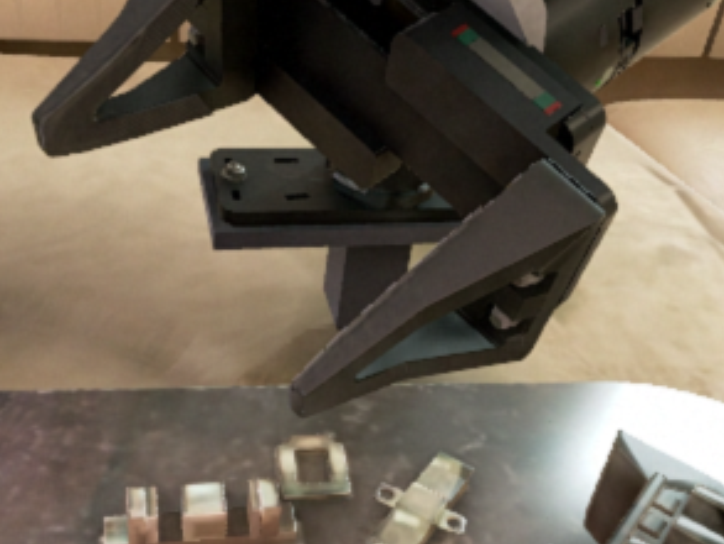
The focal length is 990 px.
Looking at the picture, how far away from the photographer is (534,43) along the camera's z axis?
0.252 m

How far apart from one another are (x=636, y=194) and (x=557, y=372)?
25.5cm

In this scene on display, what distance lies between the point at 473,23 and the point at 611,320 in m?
0.489

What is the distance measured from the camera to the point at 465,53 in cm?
24.6

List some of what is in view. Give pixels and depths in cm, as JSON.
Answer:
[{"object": "metal contact bracket", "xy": [423, 508], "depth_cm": 40.3}]

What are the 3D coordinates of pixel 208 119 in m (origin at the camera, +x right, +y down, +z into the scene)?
(-0.129, -0.128, 0.857)

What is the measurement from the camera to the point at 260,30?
29.9cm

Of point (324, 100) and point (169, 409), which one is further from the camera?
point (169, 409)

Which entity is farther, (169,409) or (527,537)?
(169,409)

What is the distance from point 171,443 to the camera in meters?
0.435

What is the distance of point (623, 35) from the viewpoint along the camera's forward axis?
290 millimetres

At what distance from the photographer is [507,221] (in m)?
0.226

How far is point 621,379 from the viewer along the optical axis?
0.666 m

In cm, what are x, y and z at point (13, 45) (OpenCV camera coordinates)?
(-36.9, -23.9, 108.9)

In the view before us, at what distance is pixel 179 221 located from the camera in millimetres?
768

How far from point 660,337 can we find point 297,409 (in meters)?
0.520

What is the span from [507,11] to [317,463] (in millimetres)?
249

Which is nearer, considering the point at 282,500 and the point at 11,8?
the point at 282,500
